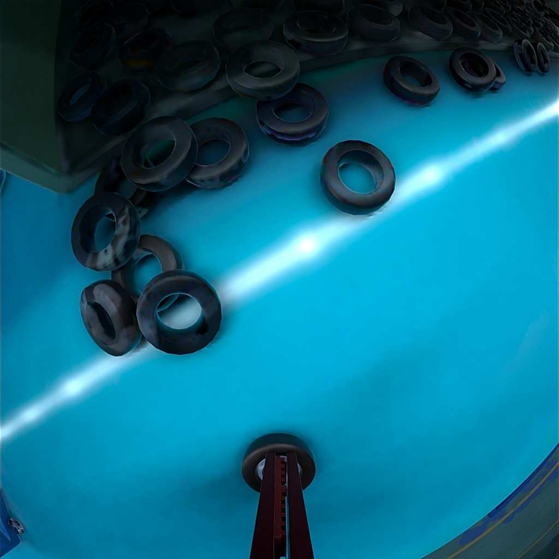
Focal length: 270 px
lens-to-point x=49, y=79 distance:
10 centimetres
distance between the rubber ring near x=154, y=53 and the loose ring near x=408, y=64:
15 centimetres
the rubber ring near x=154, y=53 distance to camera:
10 centimetres
